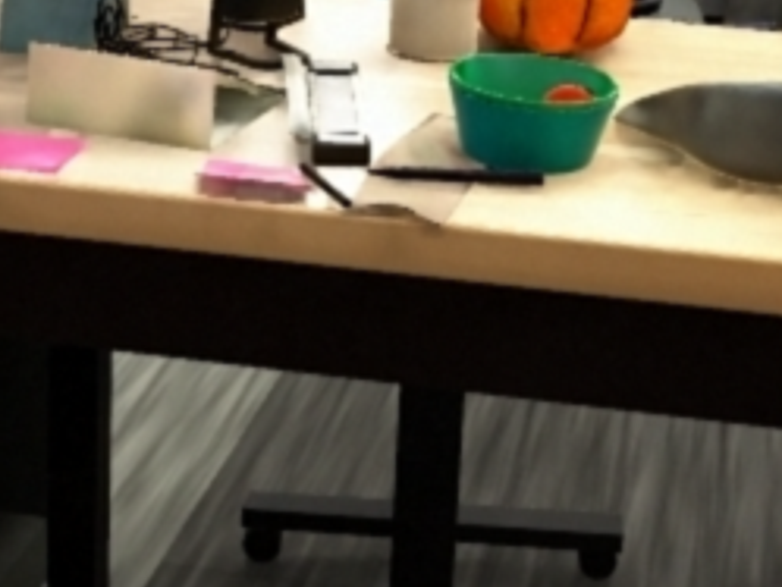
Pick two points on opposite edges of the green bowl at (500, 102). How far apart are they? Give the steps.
True span ~ 10.8 cm
Edges: (452, 103), (609, 123)
Span in the image = sqrt((609 - 452)**2 + (123 - 103)**2) = 158 px
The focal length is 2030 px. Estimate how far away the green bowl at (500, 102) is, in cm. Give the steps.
Depth = focal length * true span / span in the image = 2030 * 10.8 / 158 = 138.8 cm
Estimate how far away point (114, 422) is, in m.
3.28
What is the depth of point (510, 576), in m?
2.85
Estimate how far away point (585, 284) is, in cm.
128.2
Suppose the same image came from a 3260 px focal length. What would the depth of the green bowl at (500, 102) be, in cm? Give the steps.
Depth = focal length * true span / span in the image = 3260 * 10.8 / 158 = 222.8 cm
